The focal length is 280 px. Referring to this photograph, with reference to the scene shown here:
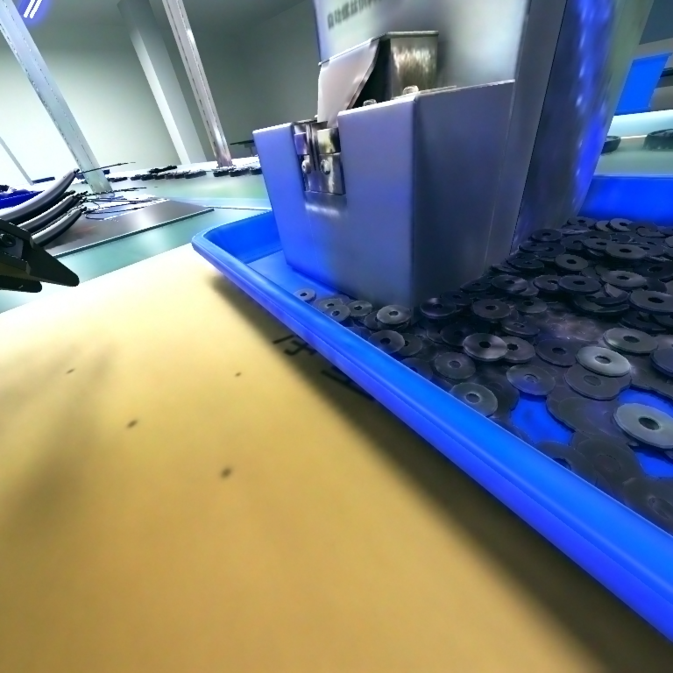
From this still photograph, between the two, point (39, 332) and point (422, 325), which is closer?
point (422, 325)

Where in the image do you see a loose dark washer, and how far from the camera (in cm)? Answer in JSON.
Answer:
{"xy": [500, 350], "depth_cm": 10.4}

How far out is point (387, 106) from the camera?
9.2cm

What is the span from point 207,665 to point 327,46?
0.263 meters

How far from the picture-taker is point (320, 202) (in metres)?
0.147

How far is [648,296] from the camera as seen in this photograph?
10.8 centimetres

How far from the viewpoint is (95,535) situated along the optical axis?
0.282ft

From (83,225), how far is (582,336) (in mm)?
722

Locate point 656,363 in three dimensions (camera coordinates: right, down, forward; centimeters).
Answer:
(10.5, 0.9, 9.3)

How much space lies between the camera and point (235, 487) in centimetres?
9.2

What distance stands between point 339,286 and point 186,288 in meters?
0.134

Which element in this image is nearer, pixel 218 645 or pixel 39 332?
pixel 218 645

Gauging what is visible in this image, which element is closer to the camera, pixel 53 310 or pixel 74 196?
pixel 53 310

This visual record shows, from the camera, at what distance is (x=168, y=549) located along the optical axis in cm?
8.0

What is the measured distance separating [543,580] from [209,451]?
0.333 ft

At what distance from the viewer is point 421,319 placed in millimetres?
137

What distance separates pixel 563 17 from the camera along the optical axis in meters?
0.109

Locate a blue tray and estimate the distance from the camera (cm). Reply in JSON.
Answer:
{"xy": [562, 507], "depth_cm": 4.6}

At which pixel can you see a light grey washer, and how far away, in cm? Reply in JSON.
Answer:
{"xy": [645, 436], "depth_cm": 7.8}

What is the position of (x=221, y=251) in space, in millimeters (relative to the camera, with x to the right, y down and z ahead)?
(-72, -53, 179)
